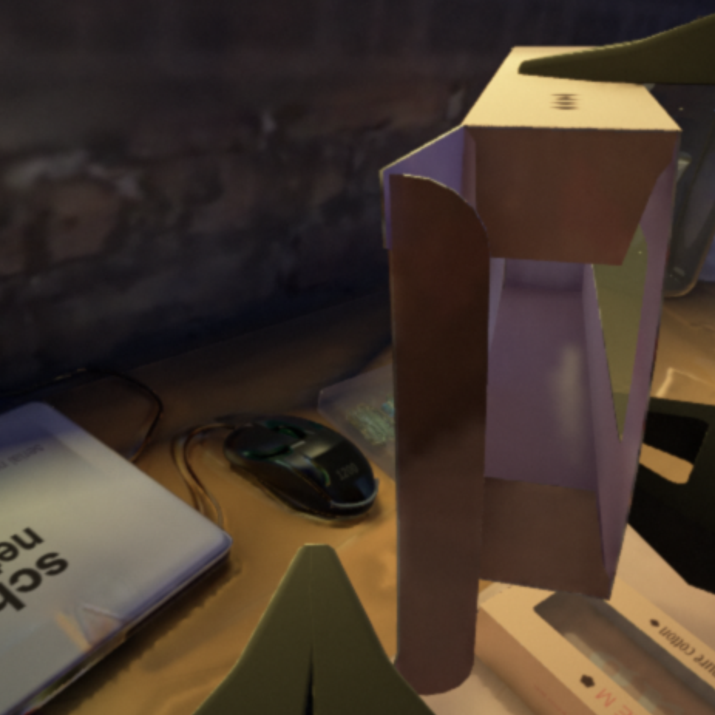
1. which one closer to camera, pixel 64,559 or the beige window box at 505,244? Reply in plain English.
the beige window box at 505,244
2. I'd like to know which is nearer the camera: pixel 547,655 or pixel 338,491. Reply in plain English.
Pixel 547,655, I think.
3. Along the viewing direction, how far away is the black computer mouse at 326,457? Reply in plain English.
The black computer mouse at 326,457 sits about 0.535 meters away.
